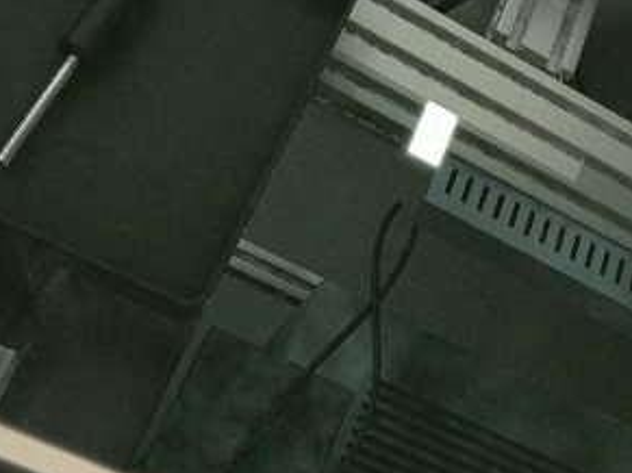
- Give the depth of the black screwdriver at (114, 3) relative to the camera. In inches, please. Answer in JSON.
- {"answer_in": 18.5}
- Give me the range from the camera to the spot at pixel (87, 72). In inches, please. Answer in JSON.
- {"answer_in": 18.8}
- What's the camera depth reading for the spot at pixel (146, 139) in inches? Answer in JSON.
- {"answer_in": 18.6}
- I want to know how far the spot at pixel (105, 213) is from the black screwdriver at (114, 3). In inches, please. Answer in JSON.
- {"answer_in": 4.3}
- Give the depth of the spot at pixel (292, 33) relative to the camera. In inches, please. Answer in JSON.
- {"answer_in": 20.3}
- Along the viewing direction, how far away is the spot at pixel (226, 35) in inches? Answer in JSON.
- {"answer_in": 19.9}
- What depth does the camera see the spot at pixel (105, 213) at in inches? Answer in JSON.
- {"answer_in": 17.9}
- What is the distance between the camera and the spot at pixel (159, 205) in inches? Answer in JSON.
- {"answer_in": 18.2}
